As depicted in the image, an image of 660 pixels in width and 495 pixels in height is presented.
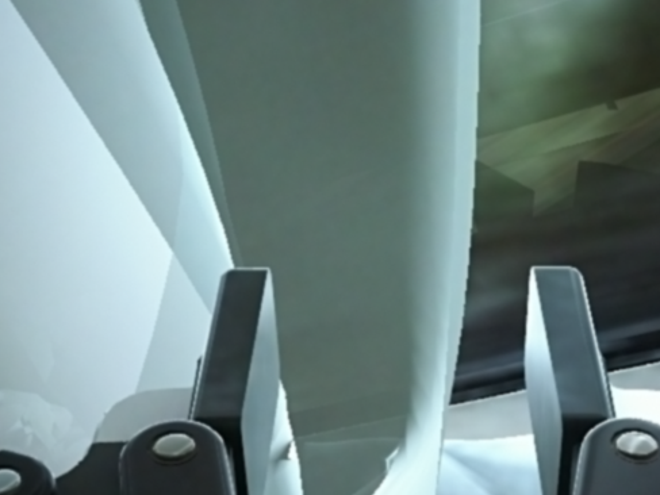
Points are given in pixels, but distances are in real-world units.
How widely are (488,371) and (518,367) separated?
16 mm

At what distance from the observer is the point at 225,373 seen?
0.151m

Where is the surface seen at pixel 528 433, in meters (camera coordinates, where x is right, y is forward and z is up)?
(0.099, 0.588, -0.093)

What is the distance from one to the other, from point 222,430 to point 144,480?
0.048 feet

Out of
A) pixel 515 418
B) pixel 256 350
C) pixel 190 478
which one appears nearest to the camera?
pixel 190 478

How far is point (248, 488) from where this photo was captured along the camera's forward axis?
14.9cm

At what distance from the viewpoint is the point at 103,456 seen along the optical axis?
143mm

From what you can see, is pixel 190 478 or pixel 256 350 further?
pixel 256 350

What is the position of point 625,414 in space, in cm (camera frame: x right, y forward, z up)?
(3.7, 14.6, -2.1)

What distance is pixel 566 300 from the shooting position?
0.163 m

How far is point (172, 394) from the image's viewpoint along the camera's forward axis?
0.501 ft

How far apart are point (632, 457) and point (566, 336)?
2.8 centimetres

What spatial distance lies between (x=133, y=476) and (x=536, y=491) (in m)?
0.389

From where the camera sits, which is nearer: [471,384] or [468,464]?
[468,464]

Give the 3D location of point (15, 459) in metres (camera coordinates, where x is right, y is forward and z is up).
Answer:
(-0.035, 0.135, -0.024)

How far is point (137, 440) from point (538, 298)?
59 mm

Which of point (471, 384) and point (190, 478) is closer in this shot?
point (190, 478)

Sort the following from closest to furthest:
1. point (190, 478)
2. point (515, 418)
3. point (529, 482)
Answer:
point (190, 478) → point (529, 482) → point (515, 418)

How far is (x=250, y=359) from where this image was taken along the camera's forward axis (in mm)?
153

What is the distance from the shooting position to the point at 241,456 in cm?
14.6

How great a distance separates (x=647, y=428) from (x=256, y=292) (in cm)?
5.8

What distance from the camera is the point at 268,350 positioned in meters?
0.171

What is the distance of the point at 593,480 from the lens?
128 millimetres
